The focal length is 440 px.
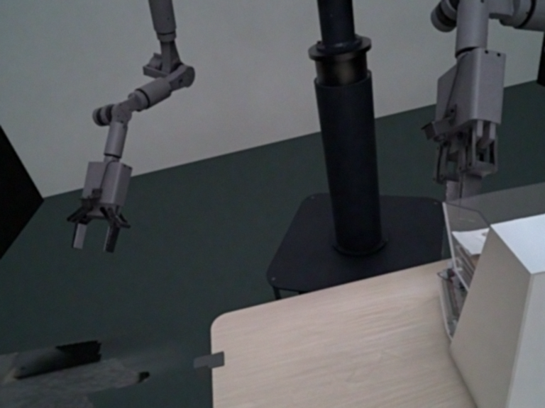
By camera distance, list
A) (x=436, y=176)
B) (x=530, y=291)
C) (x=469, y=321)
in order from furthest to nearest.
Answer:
(x=436, y=176), (x=469, y=321), (x=530, y=291)

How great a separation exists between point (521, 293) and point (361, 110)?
0.87 meters

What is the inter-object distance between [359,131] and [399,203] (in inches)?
20.28

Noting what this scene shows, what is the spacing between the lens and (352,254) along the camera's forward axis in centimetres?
140.4

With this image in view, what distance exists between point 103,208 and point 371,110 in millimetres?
721

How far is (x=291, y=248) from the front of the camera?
1505mm

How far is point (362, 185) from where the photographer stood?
50.08 inches

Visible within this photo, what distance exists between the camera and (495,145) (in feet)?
1.74

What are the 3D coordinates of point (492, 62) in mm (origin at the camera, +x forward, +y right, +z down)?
(542, 273, -175)

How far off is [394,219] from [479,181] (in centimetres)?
100.6

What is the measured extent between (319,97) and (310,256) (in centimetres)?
54.2

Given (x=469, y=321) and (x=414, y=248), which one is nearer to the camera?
(x=469, y=321)

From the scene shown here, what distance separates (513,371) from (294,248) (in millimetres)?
1127

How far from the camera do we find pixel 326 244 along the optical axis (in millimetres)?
1485

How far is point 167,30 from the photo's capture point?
1.14 m

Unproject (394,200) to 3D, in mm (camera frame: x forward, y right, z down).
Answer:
(1617, 450, -12)

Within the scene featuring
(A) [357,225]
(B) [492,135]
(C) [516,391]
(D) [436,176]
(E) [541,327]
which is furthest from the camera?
(A) [357,225]

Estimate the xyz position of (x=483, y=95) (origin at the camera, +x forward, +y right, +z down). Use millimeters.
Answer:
(534, 258, -133)

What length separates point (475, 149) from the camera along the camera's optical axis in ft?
1.78

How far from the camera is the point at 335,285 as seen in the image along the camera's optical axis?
132.5cm

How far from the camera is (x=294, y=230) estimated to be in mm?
1583

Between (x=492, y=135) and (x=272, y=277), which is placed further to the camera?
(x=272, y=277)

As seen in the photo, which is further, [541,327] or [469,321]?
[469,321]
